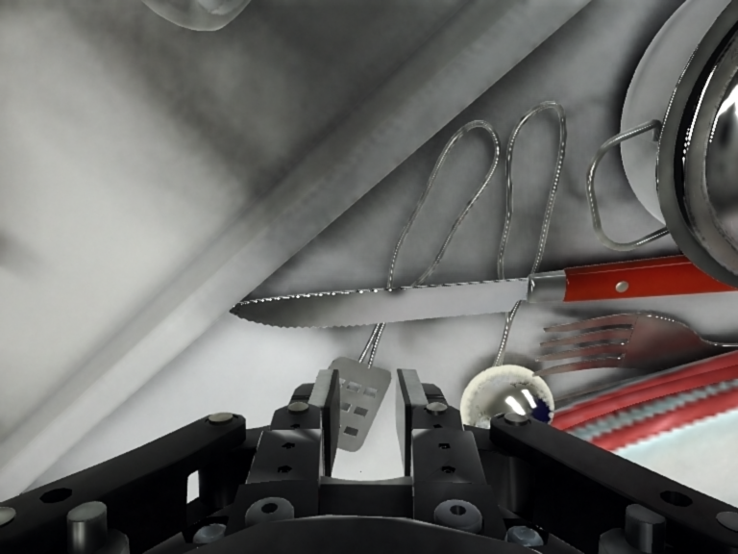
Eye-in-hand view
> In the hand cam, gripper up or down to aim squarely at the knife at (392,299)?
up
> In the image, to point at the fork at (646,339), up or down for the end effector?
up
> If the end effector travels 5 cm straight along where it's pointed, does it stop short of the knife at (392,299)? Write 1 for yes and 0 for no.
0
